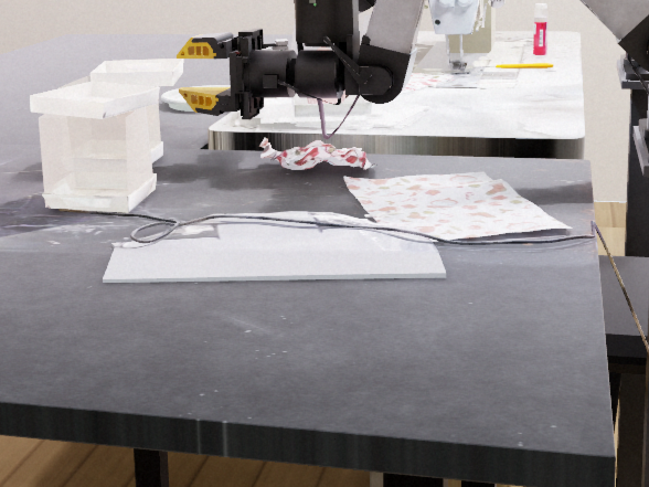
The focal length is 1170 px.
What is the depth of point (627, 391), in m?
1.894
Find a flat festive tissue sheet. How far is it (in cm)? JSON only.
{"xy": [463, 213], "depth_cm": 118.0}
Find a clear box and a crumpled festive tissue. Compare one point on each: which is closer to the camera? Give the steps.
Clear box: at (119, 138), depth ≈ 121.0 cm
Crumpled festive tissue: at (312, 151), depth ≈ 136.6 cm
Compare the depths: 121.0 < 136.6
Closer to the camera: clear box
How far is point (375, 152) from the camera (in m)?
1.474
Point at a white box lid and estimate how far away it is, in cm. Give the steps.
Location: (63, 101)
Edges: (29, 100), (157, 100)
Size in pixels = 157 - 29 = 128 px
Physical size ≈ 13.6 cm
Depth = focal length * physical size / size in pixels = 1170 * 13.6 / 128 = 124.3 cm
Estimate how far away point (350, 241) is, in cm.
108.9
